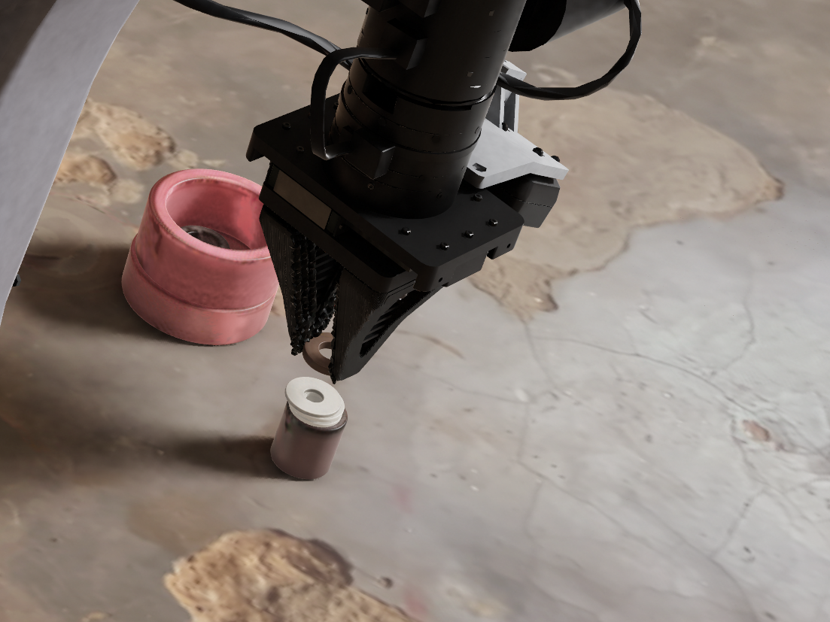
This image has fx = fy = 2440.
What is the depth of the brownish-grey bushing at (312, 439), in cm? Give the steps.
Real span: about 2.7 cm
Edges: (277, 427), (337, 448)
Apparent span = sqrt((337 - 277)^2 + (448 - 427)^2) = 64 px
Depth = focal length * real span / apparent span = 2440 * 2.7 / 64 = 102.9 cm
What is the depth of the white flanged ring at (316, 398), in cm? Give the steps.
Real span: about 2.5 cm
Edges: (287, 384), (339, 410)
Apparent span = sqrt((339 - 287)^2 + (410 - 384)^2) = 58 px
Depth = focal length * real span / apparent span = 2440 * 2.5 / 58 = 105.2 cm
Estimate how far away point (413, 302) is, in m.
1.025
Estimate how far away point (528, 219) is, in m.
1.047
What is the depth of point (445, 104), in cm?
94.0
